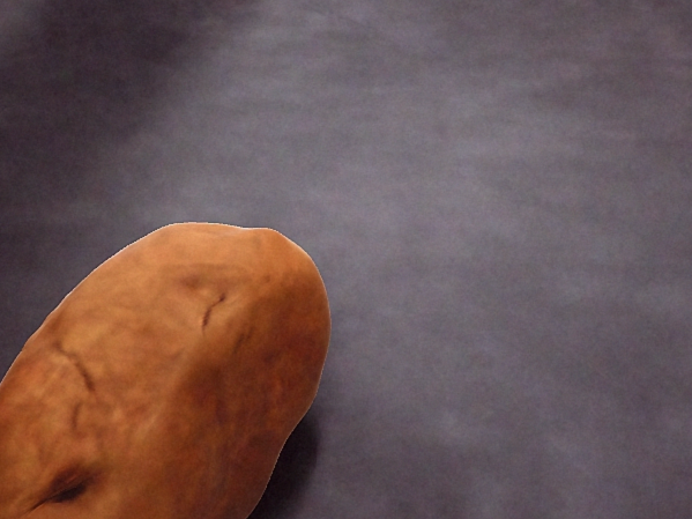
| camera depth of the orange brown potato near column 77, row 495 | 16.5cm |
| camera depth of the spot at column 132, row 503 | 16.5cm |
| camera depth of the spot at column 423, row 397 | 23.4cm |
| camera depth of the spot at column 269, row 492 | 21.4cm |
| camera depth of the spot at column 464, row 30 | 36.5cm |
